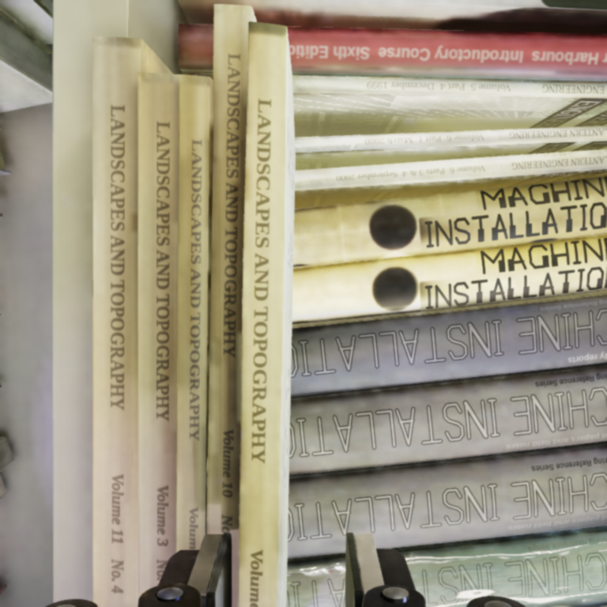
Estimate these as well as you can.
Query: Can you tell if the spot at pixel (16, 141) is closer to the camera than the thin book located at (266, 114)? Answer yes or no.
Result: no
Query: Can you tell if the spot at pixel (391, 445) is closer to the camera than the spot at pixel (255, 378)? Answer yes or no.
Result: no
Query: Can you tell if the spot at pixel (333, 339) is closer to the camera than the spot at pixel (230, 146)? Answer yes or no.
Result: no
Query: Can you tell if the spot at pixel (137, 580) is closer to the camera than the spot at pixel (370, 291)? Answer yes or no.
Result: yes
Query: Distance of the thin book located at (266, 114) relative to the spot at pixel (255, 378)? A rough figure will do. Say it as you would aloud.
Result: two inches
